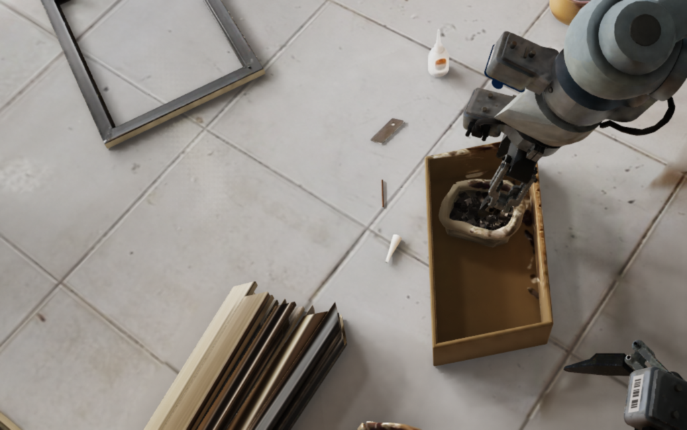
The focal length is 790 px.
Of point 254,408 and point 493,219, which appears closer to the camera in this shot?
point 254,408

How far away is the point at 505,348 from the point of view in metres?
0.939

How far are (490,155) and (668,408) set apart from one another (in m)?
0.528

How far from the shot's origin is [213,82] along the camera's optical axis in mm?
1190

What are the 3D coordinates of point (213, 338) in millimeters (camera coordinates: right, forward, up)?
(-157, 956, -149)

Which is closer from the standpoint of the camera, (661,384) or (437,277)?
(661,384)

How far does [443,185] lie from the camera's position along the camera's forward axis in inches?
42.04

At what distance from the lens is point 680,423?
55.8cm

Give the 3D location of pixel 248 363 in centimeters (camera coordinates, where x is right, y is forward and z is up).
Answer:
(-11.1, 92.9, -17.4)

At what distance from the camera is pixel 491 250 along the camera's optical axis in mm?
1013

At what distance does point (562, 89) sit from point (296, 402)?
0.452 meters

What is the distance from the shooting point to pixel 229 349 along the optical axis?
936mm

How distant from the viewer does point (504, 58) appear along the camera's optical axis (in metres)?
0.738

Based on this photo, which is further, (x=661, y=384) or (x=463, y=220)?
(x=463, y=220)

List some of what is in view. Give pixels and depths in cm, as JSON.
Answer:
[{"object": "long strip", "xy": [268, 339], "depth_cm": 94.1}, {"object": "long frame moulding", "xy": [298, 386], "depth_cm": 90.4}]

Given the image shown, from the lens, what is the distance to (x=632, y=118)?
2.457ft

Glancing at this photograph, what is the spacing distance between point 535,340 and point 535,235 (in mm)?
140

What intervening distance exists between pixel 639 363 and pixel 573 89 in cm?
25.4
